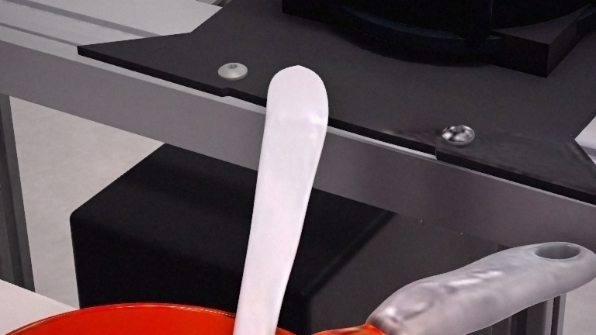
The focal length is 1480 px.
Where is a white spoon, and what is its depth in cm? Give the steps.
Pixel: (273, 205)
Edges: (254, 198), (307, 205)
Size in pixels = √((307 - 254)² + (205 - 198)²) = 53 px
True size ≈ 1.3 cm
Depth = focal length × true size / size in pixels = 1480 × 1.3 / 53 = 36.3 cm
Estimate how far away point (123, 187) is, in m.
0.70
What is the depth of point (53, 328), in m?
0.33
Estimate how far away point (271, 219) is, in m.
0.35
